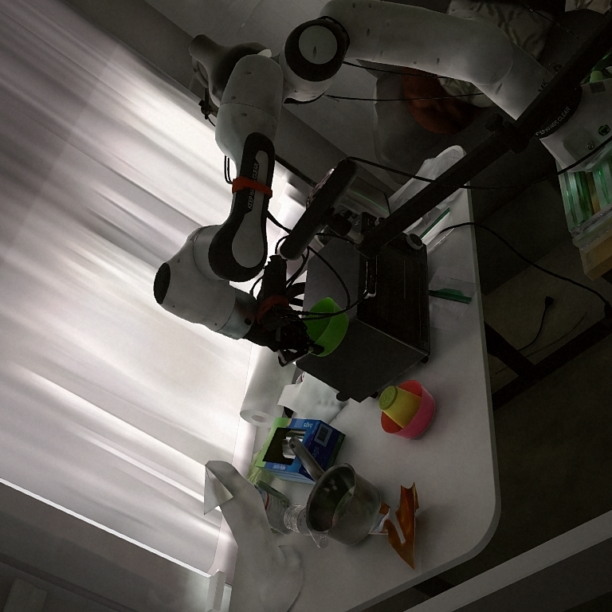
Does the translucent sheet at pixel (x=267, y=561) lie beyond 130cm of the camera?
(1) Yes
(2) No
1
What's the camera depth reading for the orange snack bag at pixel (x=398, y=523)?
(1) 236cm
(2) 367cm
(3) 151cm
3
I'd like the distance from the camera to the black power cord at pixel (x=607, y=309).
(1) 420cm
(2) 207cm
2
How far does the spot at (x=370, y=257) lie from the point of view of this shot?
(1) 86cm
(2) 57cm
(3) 129cm
3
